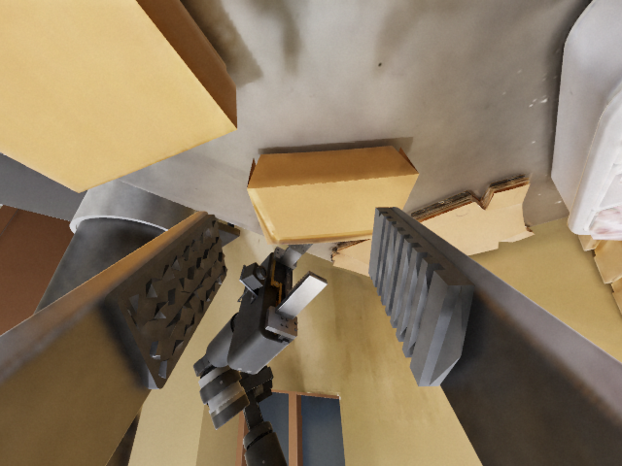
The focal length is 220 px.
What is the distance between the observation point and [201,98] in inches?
4.16

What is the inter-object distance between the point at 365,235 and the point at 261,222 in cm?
11.5

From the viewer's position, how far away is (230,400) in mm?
337

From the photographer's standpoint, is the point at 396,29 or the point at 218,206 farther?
the point at 218,206

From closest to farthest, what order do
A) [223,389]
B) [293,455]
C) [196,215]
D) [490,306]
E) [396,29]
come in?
[490,306] < [196,215] < [396,29] < [223,389] < [293,455]

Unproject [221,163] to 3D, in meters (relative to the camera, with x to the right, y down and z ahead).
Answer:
(-0.092, -0.071, 0.224)

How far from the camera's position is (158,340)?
0.041 metres

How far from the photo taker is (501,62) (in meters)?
0.156

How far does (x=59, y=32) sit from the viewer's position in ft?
0.281

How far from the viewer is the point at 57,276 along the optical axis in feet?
1.030

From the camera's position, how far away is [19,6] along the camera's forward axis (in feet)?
0.261

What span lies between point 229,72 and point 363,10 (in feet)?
0.302

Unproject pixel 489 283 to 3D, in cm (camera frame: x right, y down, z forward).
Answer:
(2.6, 0.8, 3.3)

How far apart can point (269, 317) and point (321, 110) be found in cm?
20.6

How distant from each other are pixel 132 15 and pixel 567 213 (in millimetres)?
550

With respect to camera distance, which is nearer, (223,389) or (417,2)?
(417,2)

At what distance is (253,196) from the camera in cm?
18.6

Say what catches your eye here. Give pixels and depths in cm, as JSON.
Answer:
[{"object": "flattened brown cardboard boxes", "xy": [468, 225], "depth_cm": 33.4}]
